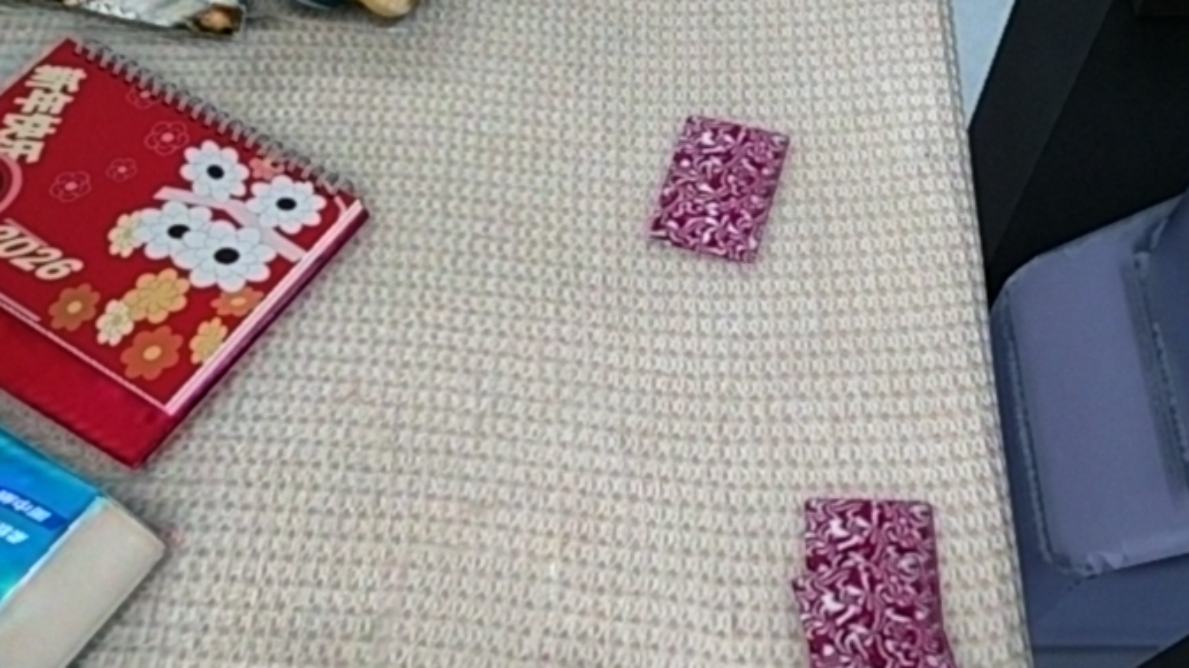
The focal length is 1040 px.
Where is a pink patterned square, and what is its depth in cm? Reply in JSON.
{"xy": [734, 158], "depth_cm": 54.5}
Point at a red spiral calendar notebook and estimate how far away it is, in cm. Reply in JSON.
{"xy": [161, 285], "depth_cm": 49.4}
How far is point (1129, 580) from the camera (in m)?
0.67
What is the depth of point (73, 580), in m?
0.40
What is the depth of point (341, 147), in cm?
54.9
